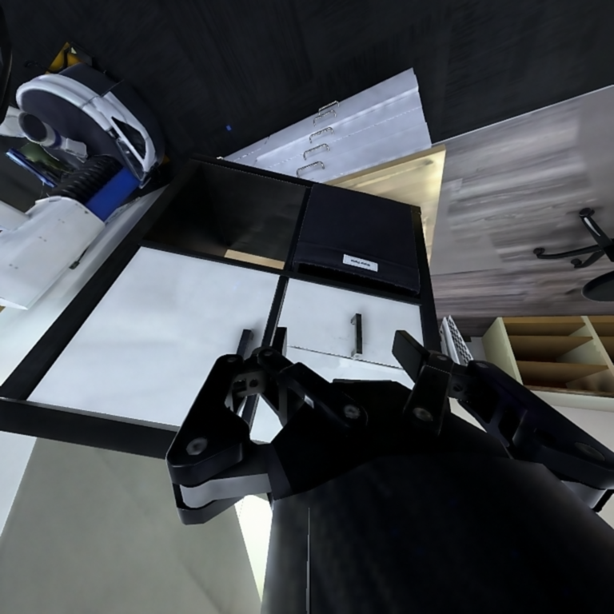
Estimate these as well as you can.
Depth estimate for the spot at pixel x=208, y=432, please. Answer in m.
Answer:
0.066 meters
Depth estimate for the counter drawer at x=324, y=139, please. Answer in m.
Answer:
0.875 meters
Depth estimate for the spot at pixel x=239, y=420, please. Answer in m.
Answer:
0.071 meters
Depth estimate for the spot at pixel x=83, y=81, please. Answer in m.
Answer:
1.081 meters
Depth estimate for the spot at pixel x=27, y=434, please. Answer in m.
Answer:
0.291 meters
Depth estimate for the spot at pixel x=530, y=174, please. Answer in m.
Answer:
1.258 meters
